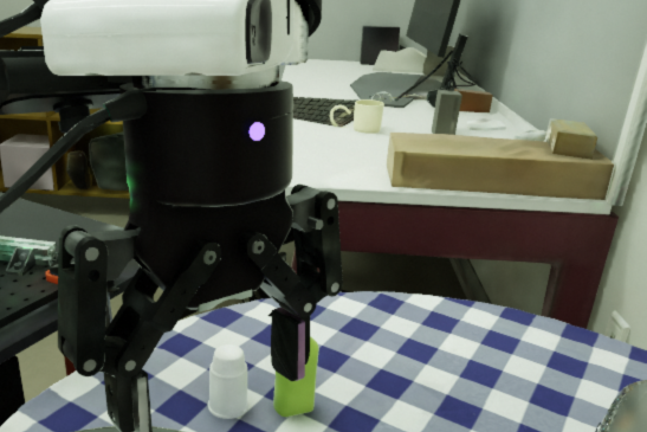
In camera coordinates, the white bottle at (227, 395) has a depth of 0.65 metres.
From where the picture was taken, the grey box at (441, 118) is about 1.77 metres away.
Checking the small box at (581, 134) against the computer screen, the one with less depth is the small box.
The white bottle at (227, 395) has a width of 0.04 metres.
